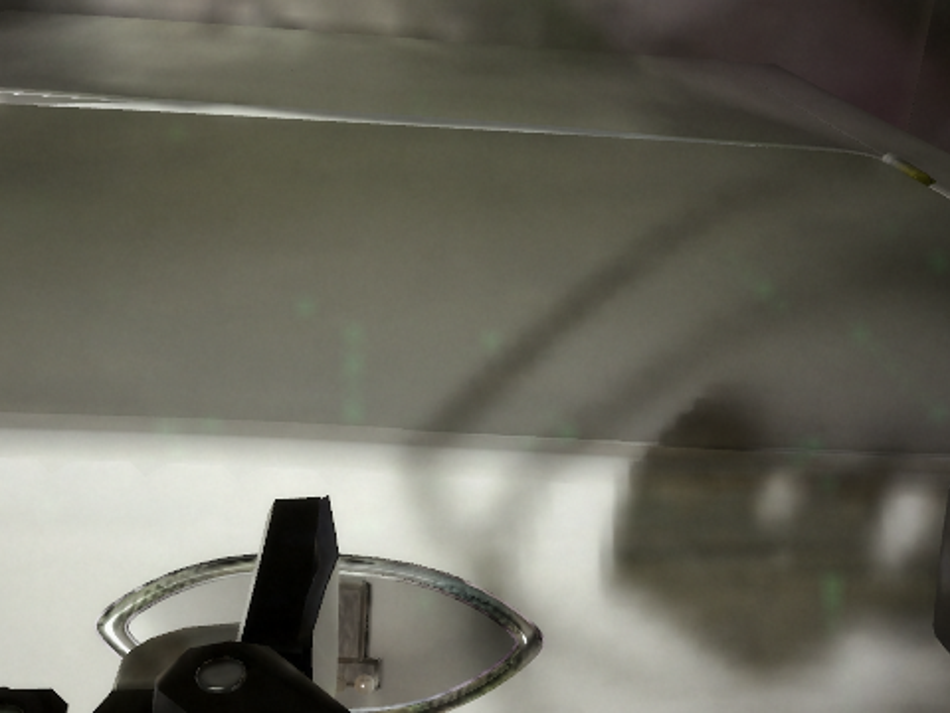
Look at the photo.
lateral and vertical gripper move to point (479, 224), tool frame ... Right: 8 mm and down: 34 mm
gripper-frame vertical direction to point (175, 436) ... Down
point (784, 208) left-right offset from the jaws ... Right: 145 mm
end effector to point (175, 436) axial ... 123 mm
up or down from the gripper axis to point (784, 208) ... Down
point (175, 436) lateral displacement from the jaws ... Left: 79 mm
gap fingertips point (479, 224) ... 343 mm
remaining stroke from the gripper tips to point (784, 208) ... 392 mm
